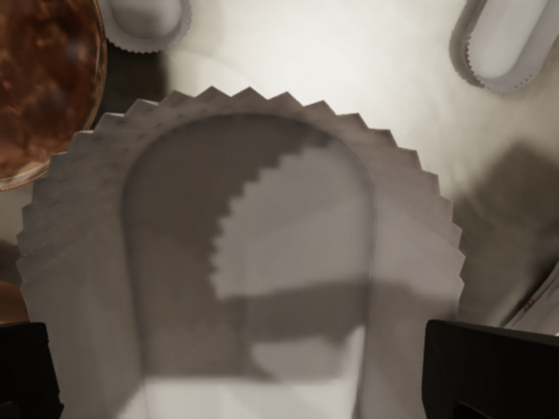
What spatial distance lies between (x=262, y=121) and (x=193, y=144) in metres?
0.01

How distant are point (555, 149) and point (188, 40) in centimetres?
30.9

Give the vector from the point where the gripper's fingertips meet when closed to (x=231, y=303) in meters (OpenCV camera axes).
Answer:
(-0.004, -0.005, 0.021)

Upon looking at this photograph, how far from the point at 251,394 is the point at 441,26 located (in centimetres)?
34.5

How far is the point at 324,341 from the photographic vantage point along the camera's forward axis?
10.8 cm

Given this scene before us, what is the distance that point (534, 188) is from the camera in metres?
0.43

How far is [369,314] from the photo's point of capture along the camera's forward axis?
10.4 centimetres

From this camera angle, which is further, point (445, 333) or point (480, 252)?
point (480, 252)

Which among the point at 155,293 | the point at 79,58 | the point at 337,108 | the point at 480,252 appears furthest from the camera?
the point at 480,252

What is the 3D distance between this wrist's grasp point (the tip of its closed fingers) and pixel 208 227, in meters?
0.03

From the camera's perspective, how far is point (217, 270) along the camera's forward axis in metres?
0.10

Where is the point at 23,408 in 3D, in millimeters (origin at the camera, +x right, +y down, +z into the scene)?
(-35, 27, 70)

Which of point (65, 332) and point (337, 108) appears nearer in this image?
point (65, 332)

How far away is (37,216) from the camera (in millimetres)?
69

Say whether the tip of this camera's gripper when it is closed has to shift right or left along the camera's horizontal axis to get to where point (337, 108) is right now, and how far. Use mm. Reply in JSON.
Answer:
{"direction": "right", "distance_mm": 51}

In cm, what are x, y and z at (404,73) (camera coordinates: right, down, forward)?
(9.6, -10.4, 38.7)

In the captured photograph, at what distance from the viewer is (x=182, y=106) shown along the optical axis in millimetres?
71

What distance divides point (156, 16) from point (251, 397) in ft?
1.02

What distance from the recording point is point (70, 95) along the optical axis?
31.4 cm

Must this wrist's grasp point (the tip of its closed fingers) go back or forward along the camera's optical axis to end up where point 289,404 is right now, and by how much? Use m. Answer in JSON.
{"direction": "forward", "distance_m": 0.032}

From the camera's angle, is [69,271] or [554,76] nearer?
[69,271]

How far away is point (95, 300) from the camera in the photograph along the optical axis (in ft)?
0.29

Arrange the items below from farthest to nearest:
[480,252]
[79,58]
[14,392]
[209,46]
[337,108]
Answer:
1. [480,252]
2. [337,108]
3. [209,46]
4. [79,58]
5. [14,392]

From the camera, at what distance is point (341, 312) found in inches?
4.13

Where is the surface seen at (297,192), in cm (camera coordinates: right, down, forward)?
(0.3, -0.3, 9.4)

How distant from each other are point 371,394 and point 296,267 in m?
0.03
